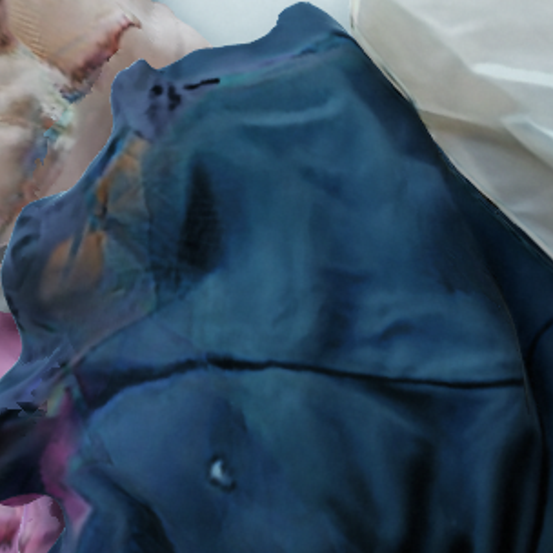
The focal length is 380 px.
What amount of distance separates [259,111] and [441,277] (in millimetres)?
74

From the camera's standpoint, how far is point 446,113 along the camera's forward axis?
0.402ft

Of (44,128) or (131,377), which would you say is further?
(44,128)

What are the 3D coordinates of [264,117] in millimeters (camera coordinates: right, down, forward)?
(-1, -50, 114)

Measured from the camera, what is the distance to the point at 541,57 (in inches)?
3.08

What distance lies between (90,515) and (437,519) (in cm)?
9.4

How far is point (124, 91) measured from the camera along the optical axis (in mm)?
117

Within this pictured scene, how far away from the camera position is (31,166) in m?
0.144

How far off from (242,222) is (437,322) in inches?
2.43

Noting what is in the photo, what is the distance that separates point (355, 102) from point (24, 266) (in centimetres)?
10.3

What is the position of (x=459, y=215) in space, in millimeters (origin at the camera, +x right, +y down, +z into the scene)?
(71, -24, 132)

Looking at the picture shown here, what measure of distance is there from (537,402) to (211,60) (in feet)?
0.507

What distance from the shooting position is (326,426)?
0.110m

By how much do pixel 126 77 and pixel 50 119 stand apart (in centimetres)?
4.2

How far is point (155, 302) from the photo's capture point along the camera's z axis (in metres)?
0.110

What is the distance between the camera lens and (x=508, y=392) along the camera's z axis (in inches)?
3.90

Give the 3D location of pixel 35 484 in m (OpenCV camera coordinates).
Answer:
(-0.058, 0.051, 0.113)

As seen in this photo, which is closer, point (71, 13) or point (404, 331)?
point (404, 331)

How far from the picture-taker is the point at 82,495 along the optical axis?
0.363 ft

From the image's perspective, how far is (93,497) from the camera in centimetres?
11.0
